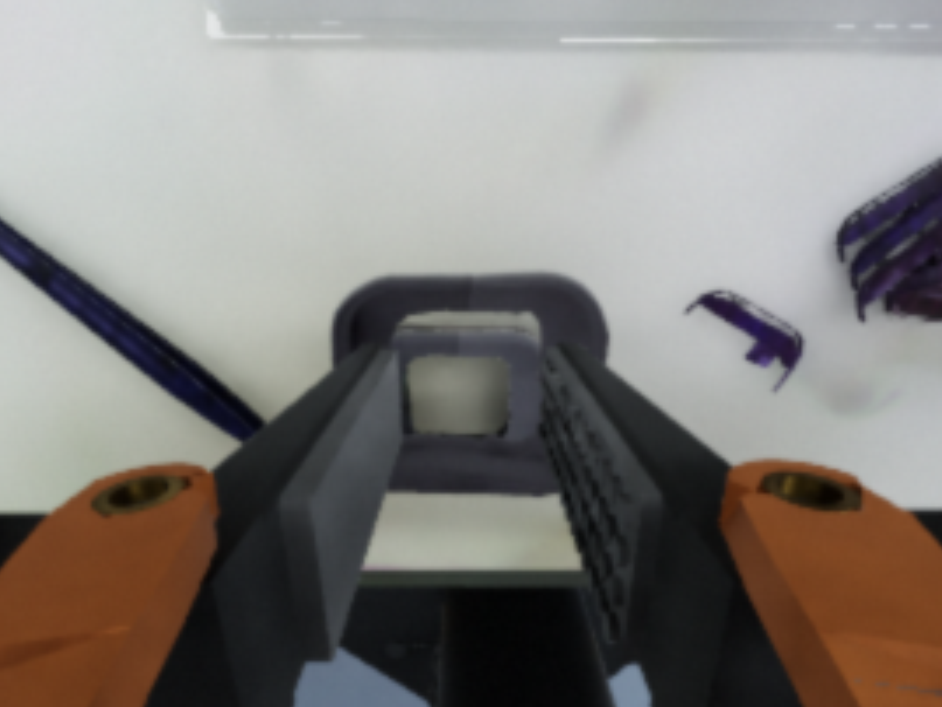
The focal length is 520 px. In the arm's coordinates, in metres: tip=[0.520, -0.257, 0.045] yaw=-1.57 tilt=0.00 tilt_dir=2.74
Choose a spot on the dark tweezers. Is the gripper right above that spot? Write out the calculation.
Dark tweezers: pixel (152, 355)
Where the gripper would land: (469, 348)
Gap right in the picture ≈ -0.096 m
Gap up in the picture ≈ -0.002 m
Picture right, in the arm's axes = (cos(yaw), sin(yaw)) = (cos(-1.57), sin(-1.57)) = (0.001, -1.000)
Picture up, in the arm's axes = (-sin(yaw), cos(yaw)) = (1.000, 0.001)
Move = gap right × picture right + gap up × picture up = -0.096 × (0.001, -1.000) + (-0.002) × (1.000, 0.001) = (-0.002, 0.096) m
New position = tip + move = (0.520, -0.257) + (-0.002, 0.096) = (0.518, -0.161) m
Length of the move = √((-0.002)² + 0.096²) = 0.096 m
Lined up (within 0.02 m)? 0.096 ≥ 0.02, so no
